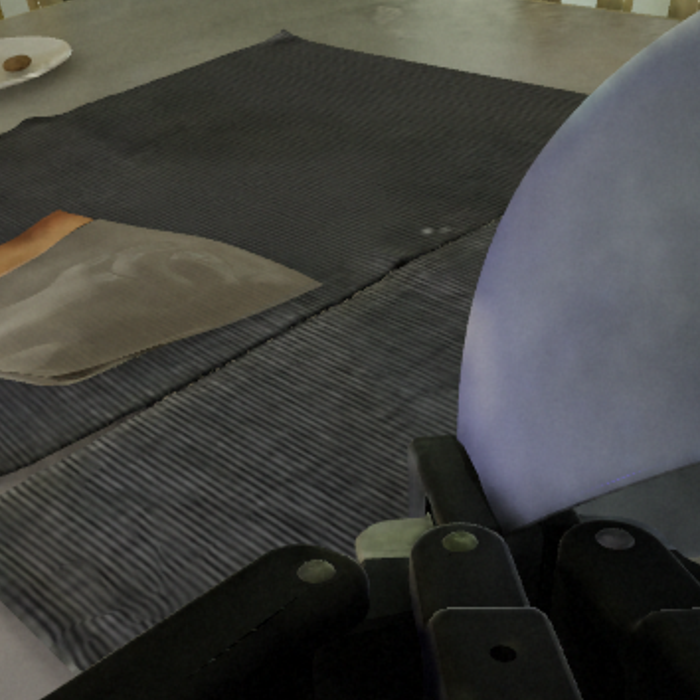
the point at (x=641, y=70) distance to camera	0.145m
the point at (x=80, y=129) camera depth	0.651m
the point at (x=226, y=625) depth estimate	0.106m
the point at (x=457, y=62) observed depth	0.701m
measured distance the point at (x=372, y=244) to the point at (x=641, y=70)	0.329m
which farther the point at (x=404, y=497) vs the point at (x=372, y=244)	The point at (x=372, y=244)
